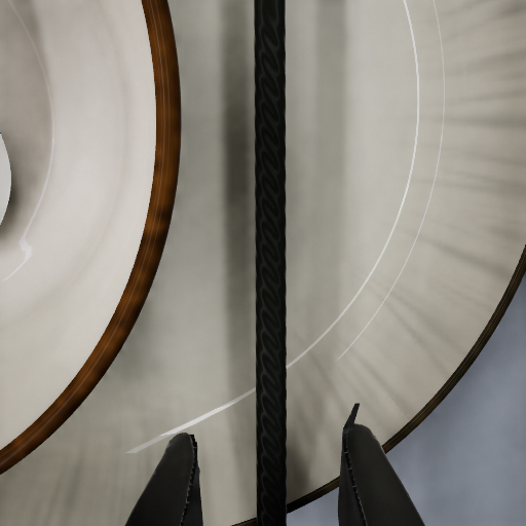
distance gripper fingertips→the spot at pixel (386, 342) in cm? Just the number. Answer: 4.7
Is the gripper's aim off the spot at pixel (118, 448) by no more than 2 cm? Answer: No.
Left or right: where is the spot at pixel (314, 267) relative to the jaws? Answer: right
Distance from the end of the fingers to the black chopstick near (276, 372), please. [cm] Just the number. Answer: 1.9
